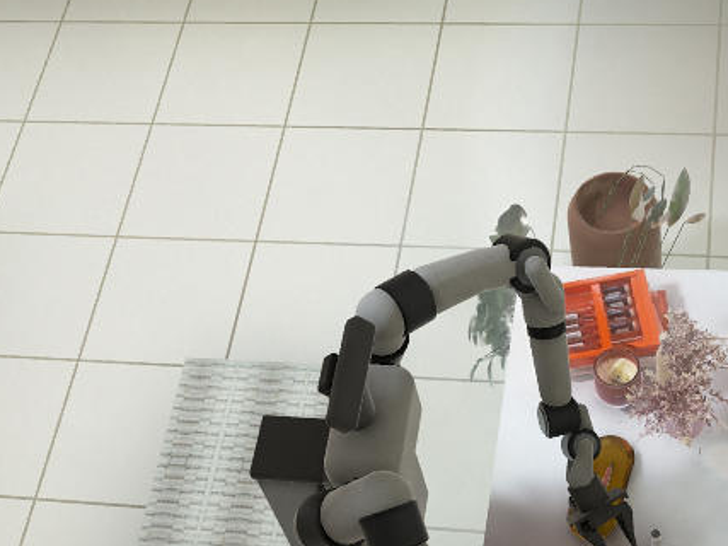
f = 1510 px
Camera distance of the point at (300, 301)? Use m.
The camera is 4.08 m from the point at (300, 301).
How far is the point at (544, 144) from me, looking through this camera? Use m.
Around 4.24 m.
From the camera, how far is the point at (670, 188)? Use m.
4.08 m, roughly.
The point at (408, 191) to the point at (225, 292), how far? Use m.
I'd say 0.58 m.
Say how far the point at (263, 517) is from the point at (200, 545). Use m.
approx 0.17 m
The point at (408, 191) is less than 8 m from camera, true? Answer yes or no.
Yes
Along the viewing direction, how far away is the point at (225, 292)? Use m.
4.14 m from the camera.
